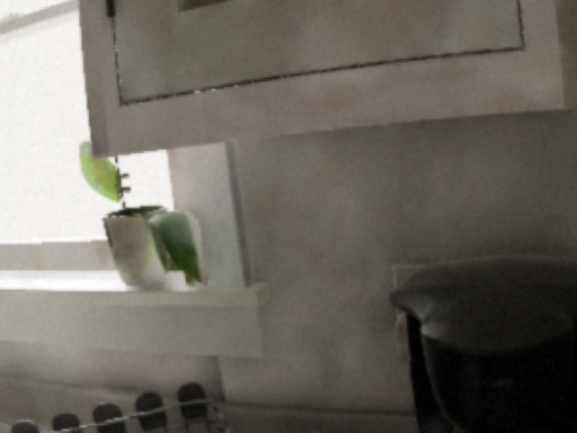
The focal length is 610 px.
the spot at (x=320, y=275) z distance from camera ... 0.779 m
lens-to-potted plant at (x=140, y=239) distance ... 0.843 m
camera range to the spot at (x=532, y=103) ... 0.339 m
